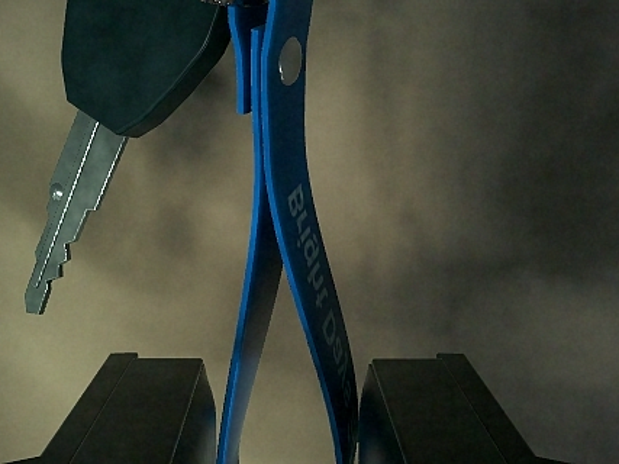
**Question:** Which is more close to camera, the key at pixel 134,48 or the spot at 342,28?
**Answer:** The key at pixel 134,48

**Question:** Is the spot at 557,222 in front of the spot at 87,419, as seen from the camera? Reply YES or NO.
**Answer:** NO

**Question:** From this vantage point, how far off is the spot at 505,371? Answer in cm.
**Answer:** 19.0 cm

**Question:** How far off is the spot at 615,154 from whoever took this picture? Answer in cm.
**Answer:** 17.4 cm

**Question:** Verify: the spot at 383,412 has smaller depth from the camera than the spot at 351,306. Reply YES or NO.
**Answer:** YES

